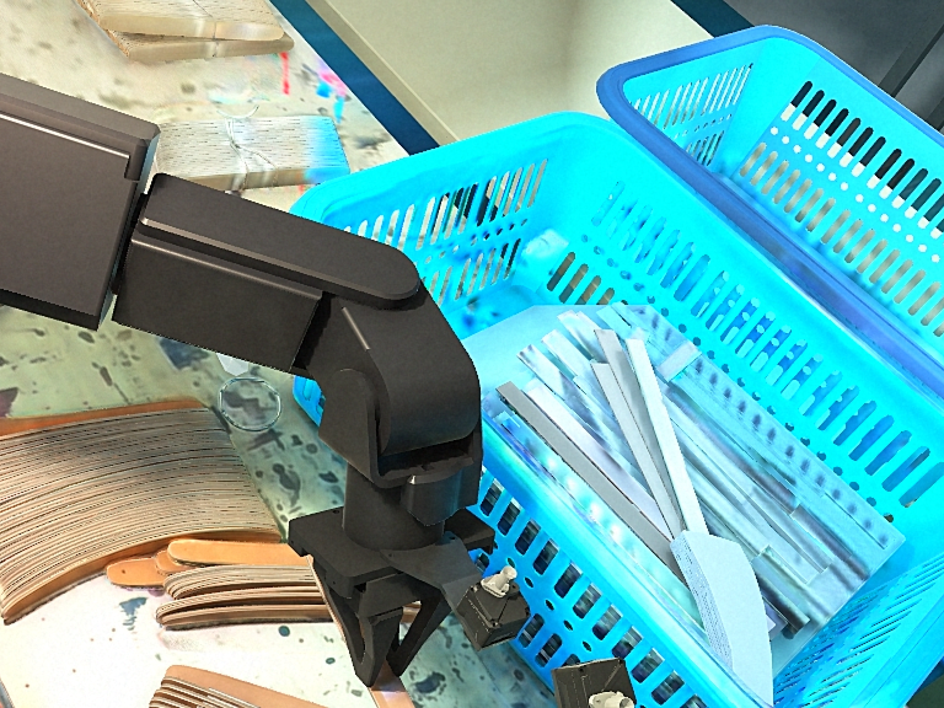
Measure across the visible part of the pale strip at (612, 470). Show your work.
True size ≈ 13.8 cm
Endpoints: (533, 388), (667, 526)
Size in pixels = √((667 - 533)² + (526 - 388)²) = 192 px
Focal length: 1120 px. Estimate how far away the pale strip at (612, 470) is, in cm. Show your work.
Depth = focal length × true size / size in pixels = 1120 × 13.8 / 192 = 80.5 cm
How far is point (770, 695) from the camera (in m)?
0.689
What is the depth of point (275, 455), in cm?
86.8
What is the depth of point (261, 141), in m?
1.094
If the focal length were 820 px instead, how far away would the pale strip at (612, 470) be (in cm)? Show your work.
Depth = focal length × true size / size in pixels = 820 × 13.8 / 192 = 58.9 cm
